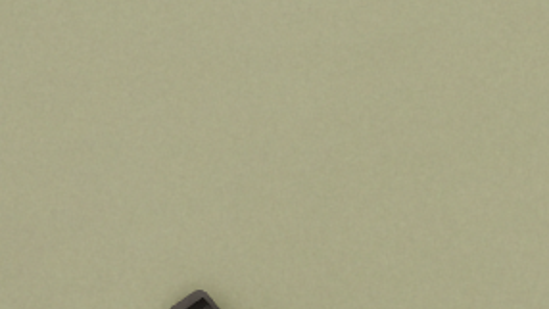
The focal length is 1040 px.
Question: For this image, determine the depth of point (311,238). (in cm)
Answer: 52.8

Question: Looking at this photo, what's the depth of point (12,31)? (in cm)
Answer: 56.6

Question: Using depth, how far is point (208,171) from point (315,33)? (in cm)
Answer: 10.3

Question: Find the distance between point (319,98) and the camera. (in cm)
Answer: 56.4

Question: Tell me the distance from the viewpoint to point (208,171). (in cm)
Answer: 54.0

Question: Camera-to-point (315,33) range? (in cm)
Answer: 58.1

